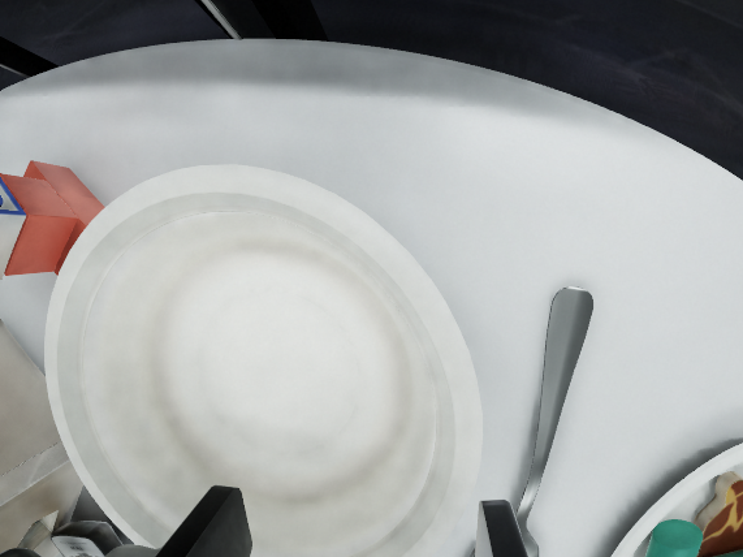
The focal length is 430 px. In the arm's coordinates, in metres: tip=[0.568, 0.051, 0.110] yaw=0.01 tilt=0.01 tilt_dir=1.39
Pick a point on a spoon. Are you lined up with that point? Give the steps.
Spoon: at (565, 327)
Going straight down, the gripper lands at: (380, 409)
Offset right in the picture ~ 0.075 m
Offset up in the picture ~ 0.032 m
Picture right, in the arm's axes = (cos(yaw), sin(yaw)) = (cos(0.01), sin(0.01)) = (1.000, 0.010)
Picture up, in the arm's axes = (-sin(yaw), cos(yaw)) = (-0.010, 1.000)
Move = offset right * picture right + offset up * picture up = 0.075 * (1.000, 0.010) + 0.032 * (-0.010, 1.000) = (0.075, 0.033) m
Goal = tip + move = (0.568, 0.051) + (0.075, 0.033) = (0.643, 0.084) m
Length of the move = sqrt(0.075**2 + 0.033**2) = 0.082 m
Lined up (within 0.02 m)? 0.082 >= 0.02, so no
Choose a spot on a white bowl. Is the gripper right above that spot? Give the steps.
White bowl: at (314, 337)
Going straight down, the gripper lands at: (380, 409)
Offset right in the picture ~ -0.027 m
Offset up in the picture ~ 0.028 m
Picture right, in the arm's axes = (cos(yaw), sin(yaw)) = (cos(0.01), sin(0.01)) = (1.000, 0.010)
Picture up, in the arm's axes = (-sin(yaw), cos(yaw)) = (-0.010, 1.000)
Move = offset right * picture right + offset up * picture up = -0.027 * (1.000, 0.010) + 0.028 * (-0.010, 1.000) = (-0.027, 0.028) m
Goal = tip + move = (0.568, 0.051) + (-0.027, 0.028) = (0.541, 0.079) m
Length of the move = sqrt((-0.027)**2 + 0.028**2) = 0.039 m
Lined up (within 0.02 m)? 0.039 >= 0.02, so no
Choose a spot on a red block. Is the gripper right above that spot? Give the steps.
Red block: at (44, 254)
Going straight down, the gripper lands at: (380, 409)
Offset right in the picture ~ -0.137 m
Offset up in the picture ~ 0.063 m
Picture right, in the arm's axes = (cos(yaw), sin(yaw)) = (cos(0.01), sin(0.01)) = (1.000, 0.010)
Picture up, in the arm's axes = (-sin(yaw), cos(yaw)) = (-0.010, 1.000)
Move = offset right * picture right + offset up * picture up = -0.137 * (1.000, 0.010) + 0.063 * (-0.010, 1.000) = (-0.138, 0.062) m
Goal = tip + move = (0.568, 0.051) + (-0.138, 0.062) = (0.430, 0.113) m
Length of the move = sqrt((-0.138)**2 + 0.062**2) = 0.151 m
Lined up (within 0.02 m)? 0.151 >= 0.02, so no
